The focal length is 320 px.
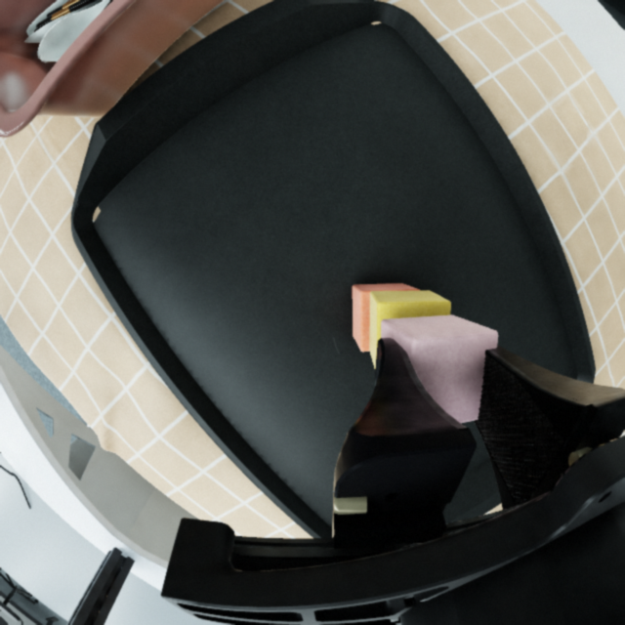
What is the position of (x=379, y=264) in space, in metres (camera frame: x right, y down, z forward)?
(0.043, -0.031, 0.202)

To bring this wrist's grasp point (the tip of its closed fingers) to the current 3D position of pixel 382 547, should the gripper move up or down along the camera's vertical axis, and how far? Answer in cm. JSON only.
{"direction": "down", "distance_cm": 3.1}

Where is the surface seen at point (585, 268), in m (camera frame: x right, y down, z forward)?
(0.237, -0.039, 0.206)

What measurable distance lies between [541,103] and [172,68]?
0.930 ft

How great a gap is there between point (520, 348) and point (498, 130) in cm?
16.4

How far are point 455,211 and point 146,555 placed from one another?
1.519 ft

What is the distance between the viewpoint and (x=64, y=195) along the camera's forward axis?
190 millimetres

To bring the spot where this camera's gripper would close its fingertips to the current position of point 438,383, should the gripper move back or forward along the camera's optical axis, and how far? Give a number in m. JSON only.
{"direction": "back", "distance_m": 0.023}

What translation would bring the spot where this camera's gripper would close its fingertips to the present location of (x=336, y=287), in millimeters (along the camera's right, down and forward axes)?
(-30, -32, 82)

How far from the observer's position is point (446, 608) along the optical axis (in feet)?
0.102

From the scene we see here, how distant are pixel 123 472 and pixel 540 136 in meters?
0.589

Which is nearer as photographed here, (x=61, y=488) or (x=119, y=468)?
(x=61, y=488)

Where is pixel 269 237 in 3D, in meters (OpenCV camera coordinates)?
(-0.027, -0.047, 0.198)

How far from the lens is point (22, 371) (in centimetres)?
26.1

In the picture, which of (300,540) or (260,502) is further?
(260,502)

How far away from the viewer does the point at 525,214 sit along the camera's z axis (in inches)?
7.63

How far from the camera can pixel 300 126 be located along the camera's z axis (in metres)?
0.183

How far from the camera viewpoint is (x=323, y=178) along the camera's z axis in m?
0.191

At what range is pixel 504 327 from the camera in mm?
211

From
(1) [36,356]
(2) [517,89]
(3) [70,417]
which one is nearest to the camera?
(2) [517,89]

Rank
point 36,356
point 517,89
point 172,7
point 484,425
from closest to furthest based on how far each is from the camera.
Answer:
point 484,425, point 172,7, point 517,89, point 36,356

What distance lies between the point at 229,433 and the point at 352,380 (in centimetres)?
9.9

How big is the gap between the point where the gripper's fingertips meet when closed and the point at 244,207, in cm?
14.1

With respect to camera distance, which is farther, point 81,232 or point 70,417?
point 70,417

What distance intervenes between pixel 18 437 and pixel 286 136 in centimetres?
40.3

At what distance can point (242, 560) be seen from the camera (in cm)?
5.1

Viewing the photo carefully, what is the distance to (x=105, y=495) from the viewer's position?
294mm
